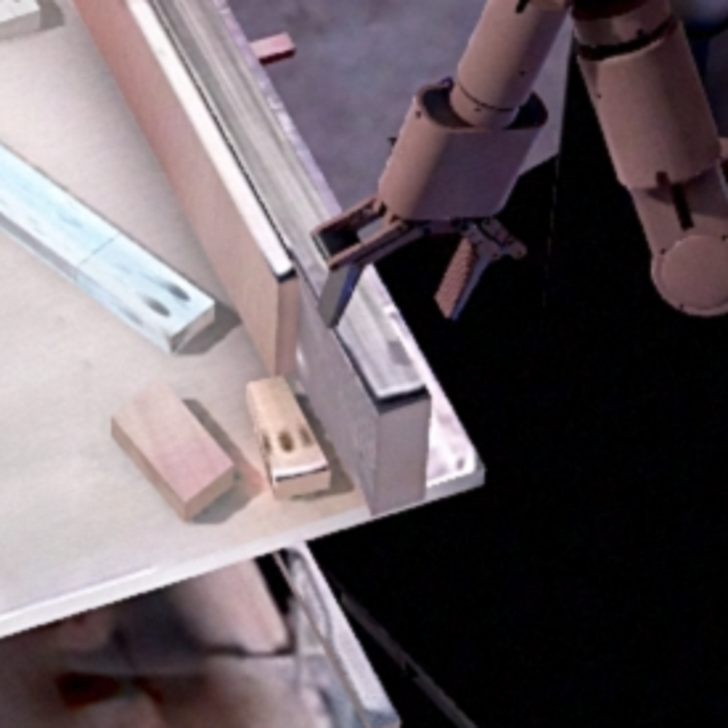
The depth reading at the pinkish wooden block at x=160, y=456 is 3.60 m.
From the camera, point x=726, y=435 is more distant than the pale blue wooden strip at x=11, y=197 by 0.57 m.
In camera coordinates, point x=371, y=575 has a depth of 4.30 m.
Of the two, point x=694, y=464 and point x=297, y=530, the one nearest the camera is point x=297, y=530.
